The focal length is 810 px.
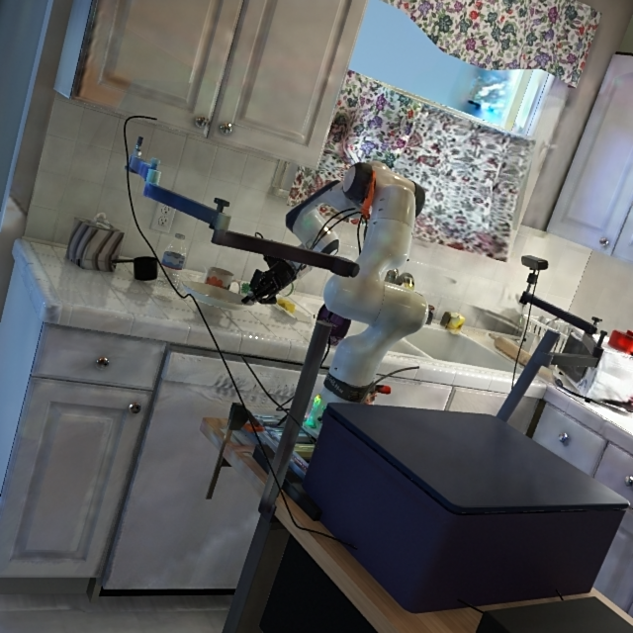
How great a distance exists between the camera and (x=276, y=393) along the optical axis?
2.384 metres

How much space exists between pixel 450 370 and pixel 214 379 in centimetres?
81.9

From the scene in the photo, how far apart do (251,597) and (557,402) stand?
1301 mm

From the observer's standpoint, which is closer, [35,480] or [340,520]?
[340,520]

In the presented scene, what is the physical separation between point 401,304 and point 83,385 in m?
0.872

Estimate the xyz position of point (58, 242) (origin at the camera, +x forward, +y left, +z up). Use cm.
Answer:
(259.7, 82.3, 23.5)

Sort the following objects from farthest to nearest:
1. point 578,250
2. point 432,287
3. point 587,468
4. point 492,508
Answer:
point 578,250 → point 432,287 → point 587,468 → point 492,508

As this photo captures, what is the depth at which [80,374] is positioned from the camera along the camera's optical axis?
211.9cm

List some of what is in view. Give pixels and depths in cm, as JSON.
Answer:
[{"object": "base cabinet door", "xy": [84, 426], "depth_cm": 217.4}, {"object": "kitchen drawer", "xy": [91, 348], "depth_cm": 210.8}, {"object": "cream plate", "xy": [219, 301], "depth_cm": 225.5}, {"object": "dark navy box", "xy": [445, 457], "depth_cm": 156.4}]

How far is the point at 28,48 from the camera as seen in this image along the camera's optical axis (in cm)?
266.5

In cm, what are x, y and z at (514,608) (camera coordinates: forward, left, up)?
(141.6, -34.5, -50.9)

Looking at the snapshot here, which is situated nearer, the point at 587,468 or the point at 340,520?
the point at 340,520

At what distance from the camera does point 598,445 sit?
266.9 cm

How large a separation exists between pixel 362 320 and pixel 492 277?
1654 mm

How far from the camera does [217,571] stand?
251.3 centimetres

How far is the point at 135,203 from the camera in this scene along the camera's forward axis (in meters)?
2.661

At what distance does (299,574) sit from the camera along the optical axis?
1.765 m

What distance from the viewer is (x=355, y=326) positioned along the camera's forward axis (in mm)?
3069
